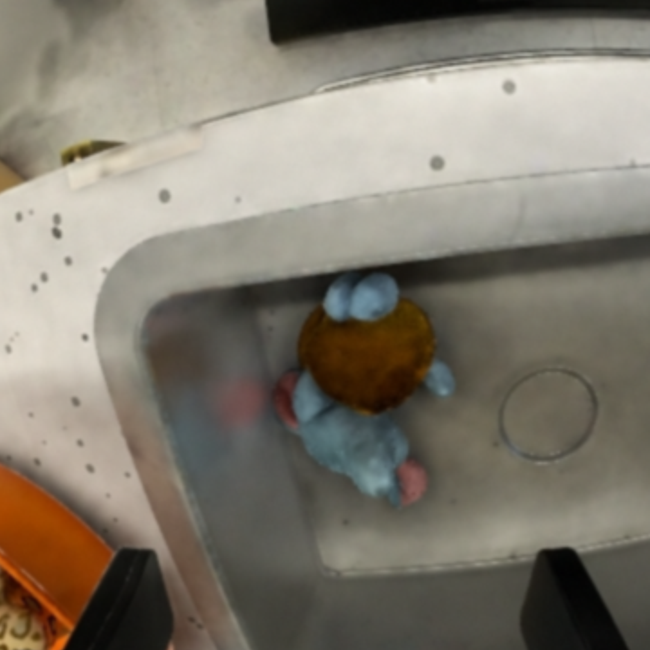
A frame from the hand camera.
Which is the closer one to the gripper tips, the plush toy at <349, 381> or the spot at <567, 74>?
[A] the spot at <567, 74>
[B] the plush toy at <349, 381>
B

How far forward until the jaws are level with the spot at <645, 129> in cm?
2.6 cm

Side offset from my fingertips to the spot at <645, 129>?
[A] 6.5 cm to the left
[B] 6.5 cm to the right
B

Please tell me how far I should go up or down in the gripper's frame to center on the spot at <645, 129>.
[A] 8.6 cm up
[B] 8.6 cm down
A

